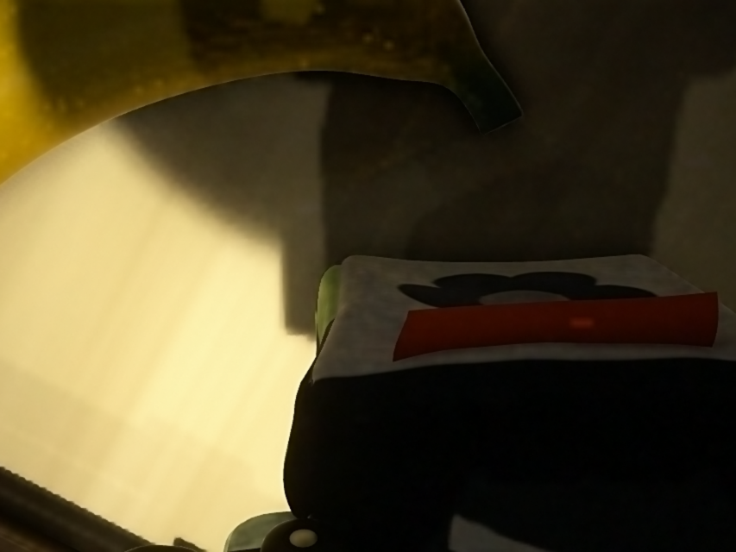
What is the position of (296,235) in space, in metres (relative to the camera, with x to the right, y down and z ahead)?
(-0.018, -0.010, 0.206)

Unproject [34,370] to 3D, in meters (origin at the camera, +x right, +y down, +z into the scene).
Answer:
(-0.087, 0.025, 0.213)

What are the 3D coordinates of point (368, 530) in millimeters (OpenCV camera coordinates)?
(0, 38, 125)

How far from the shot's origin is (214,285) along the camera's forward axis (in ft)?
0.69

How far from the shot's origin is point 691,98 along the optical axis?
200 millimetres

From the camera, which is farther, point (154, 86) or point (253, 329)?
point (253, 329)

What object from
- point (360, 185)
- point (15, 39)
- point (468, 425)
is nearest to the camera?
point (468, 425)

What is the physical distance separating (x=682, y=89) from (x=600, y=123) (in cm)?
2.1

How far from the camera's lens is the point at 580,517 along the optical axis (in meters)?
0.12

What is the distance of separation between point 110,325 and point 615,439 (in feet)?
0.45

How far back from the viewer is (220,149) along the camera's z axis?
201mm

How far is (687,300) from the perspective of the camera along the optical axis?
0.402ft

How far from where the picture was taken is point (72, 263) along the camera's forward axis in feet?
0.68

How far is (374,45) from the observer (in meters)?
0.17

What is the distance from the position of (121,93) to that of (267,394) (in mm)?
86

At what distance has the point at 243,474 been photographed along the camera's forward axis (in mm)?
220

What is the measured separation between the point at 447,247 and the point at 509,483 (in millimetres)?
95

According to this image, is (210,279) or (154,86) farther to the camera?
(210,279)

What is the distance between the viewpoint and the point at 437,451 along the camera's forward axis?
0.391ft

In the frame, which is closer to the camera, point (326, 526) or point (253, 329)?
point (326, 526)

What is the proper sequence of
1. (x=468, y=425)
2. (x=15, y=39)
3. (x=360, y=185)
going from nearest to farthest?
(x=468, y=425) → (x=15, y=39) → (x=360, y=185)

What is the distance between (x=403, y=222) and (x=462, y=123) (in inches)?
1.10

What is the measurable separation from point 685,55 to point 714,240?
46mm
